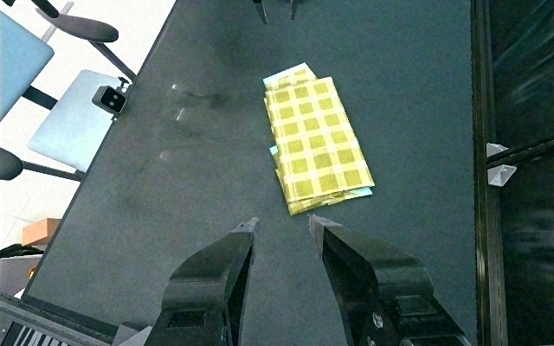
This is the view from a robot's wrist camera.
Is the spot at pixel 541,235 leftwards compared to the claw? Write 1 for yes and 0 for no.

0

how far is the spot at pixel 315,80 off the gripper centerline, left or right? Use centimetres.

8.8 centimetres to the right

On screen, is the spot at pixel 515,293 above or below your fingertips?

below

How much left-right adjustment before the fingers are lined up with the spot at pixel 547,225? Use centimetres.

33.7 centimetres to the right

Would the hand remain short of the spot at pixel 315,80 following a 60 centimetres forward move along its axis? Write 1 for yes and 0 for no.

0

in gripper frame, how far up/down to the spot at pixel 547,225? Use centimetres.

6.7 centimetres down

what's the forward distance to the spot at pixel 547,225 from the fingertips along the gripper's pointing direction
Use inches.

2.7 inches

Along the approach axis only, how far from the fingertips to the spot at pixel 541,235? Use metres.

0.067 metres

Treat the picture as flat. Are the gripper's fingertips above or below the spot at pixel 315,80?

below

